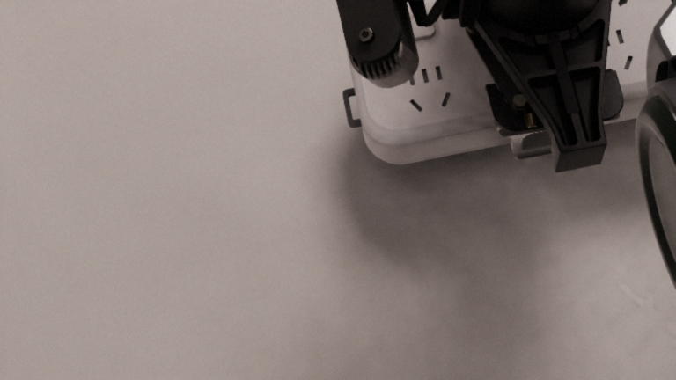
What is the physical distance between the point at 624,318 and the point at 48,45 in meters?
0.327

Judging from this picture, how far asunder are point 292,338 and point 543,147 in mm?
144

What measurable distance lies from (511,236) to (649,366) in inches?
3.53

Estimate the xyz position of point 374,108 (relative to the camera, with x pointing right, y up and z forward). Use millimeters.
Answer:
(17, 37, 815)

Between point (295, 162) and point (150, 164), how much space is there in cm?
7.1

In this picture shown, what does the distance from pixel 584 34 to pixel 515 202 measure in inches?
4.70

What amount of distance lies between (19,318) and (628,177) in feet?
0.961

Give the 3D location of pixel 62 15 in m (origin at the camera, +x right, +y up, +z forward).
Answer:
(-0.142, 0.090, 0.930)

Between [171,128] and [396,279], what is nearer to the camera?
[396,279]

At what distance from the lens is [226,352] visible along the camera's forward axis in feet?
2.699

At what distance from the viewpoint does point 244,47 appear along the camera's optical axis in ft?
2.973

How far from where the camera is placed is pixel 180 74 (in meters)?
0.903

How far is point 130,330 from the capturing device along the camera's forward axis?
834 mm

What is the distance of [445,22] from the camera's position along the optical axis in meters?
0.831

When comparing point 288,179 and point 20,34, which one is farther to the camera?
point 20,34

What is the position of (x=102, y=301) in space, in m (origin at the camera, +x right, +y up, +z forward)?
(-0.110, -0.052, 0.843)

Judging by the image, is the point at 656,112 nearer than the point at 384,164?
Yes

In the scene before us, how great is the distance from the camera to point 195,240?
0.854m

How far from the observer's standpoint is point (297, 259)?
842 mm

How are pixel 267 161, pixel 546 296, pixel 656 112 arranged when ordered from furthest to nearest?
1. pixel 267 161
2. pixel 546 296
3. pixel 656 112

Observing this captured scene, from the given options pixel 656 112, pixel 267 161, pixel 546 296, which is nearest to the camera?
pixel 656 112

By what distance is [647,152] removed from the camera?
1.436 ft

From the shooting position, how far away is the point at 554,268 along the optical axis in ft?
2.705
